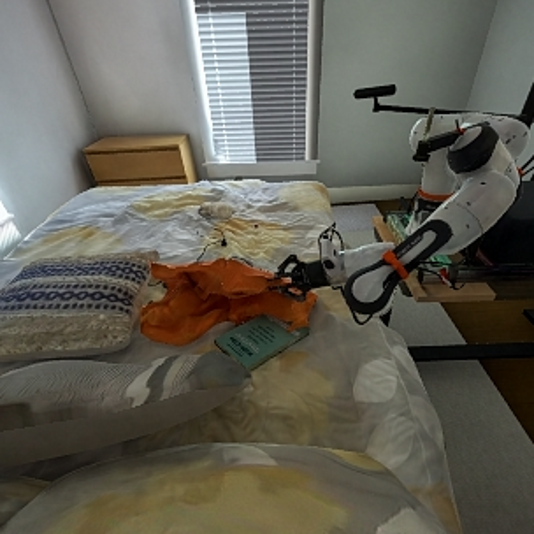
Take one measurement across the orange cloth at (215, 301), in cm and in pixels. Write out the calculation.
Physical span ≈ 51.9 cm
Endpoints: (149, 303), (315, 299)
Apparent span = √((315 − 149)² + (303 − 299)²) = 166 px
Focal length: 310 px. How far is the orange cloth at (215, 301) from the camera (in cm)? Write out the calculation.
Distance from the camera = focal length × physical span / apparent span = 310 × 51.9 / 166 = 96.9 cm
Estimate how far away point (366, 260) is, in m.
0.736
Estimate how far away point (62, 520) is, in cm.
38.9
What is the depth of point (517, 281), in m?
1.027
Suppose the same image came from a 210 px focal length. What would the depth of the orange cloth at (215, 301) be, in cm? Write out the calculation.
Distance from the camera = focal length × physical span / apparent span = 210 × 51.9 / 166 = 65.7 cm
